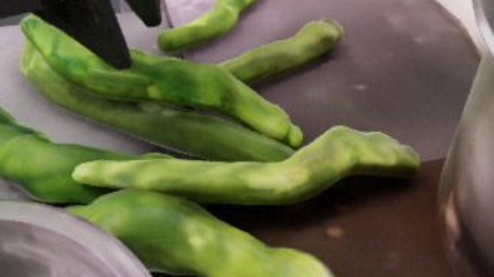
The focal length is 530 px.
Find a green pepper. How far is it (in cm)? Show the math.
Location: (53, 41)
Edge pixels: (34, 46), (288, 117)
Apparent span = sqrt((288 - 34)^2 + (117 - 46)^2) = 264 px
Actual span: about 18.3 cm
Depth = focal length * actual span / apparent span = 530 * 18.3 / 264 = 36.7 cm
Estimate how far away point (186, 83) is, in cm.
34.5
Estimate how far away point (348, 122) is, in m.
0.397
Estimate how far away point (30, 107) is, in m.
0.409
